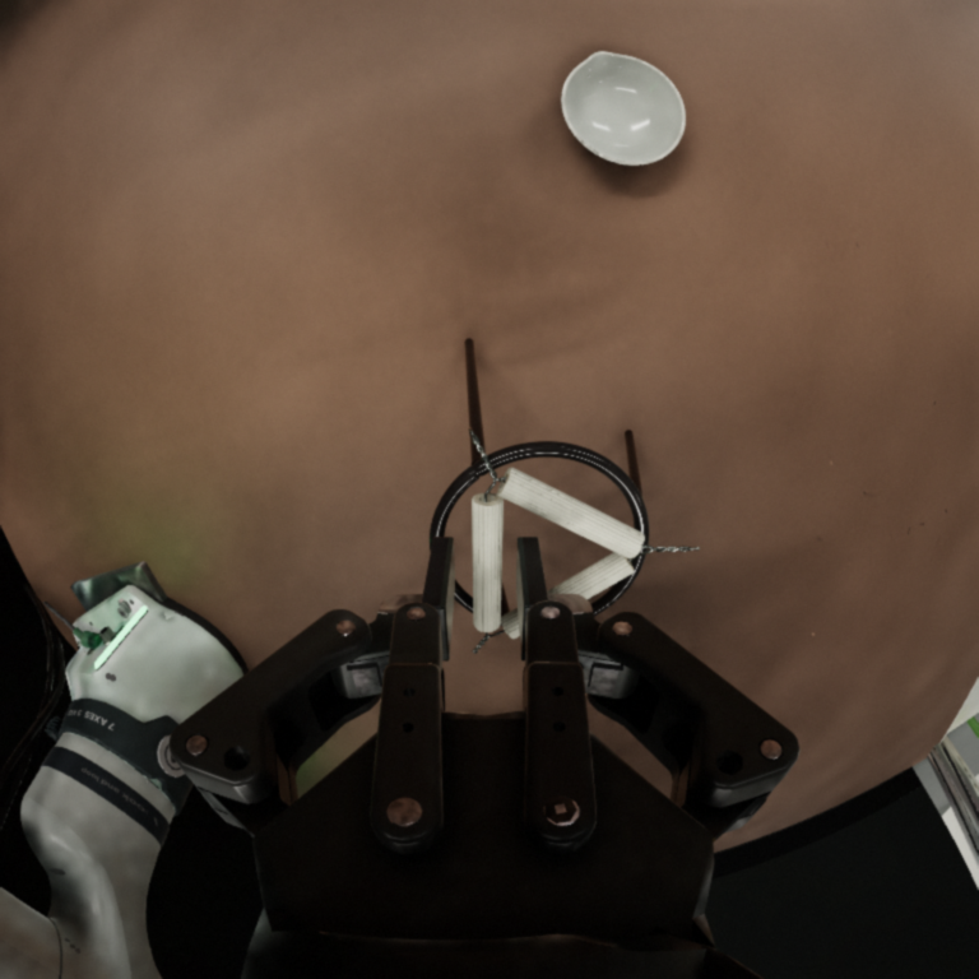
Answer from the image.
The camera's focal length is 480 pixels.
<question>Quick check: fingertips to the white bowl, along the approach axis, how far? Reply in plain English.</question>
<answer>5.1in forward.</answer>
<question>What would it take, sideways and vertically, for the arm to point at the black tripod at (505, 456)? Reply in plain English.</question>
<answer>Approximately 0.3in right and 1.4in up.</answer>
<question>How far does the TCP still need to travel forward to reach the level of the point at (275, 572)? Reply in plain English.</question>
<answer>The point at (275, 572) is 5.4in ahead.</answer>
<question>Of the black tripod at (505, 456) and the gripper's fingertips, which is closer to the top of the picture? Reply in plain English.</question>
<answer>The black tripod at (505, 456) is closer to the top edge than the gripper's fingertips.</answer>
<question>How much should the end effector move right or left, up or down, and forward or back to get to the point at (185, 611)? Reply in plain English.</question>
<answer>Should be 10.4in left, 6.0in down and 5.3in forward.</answer>
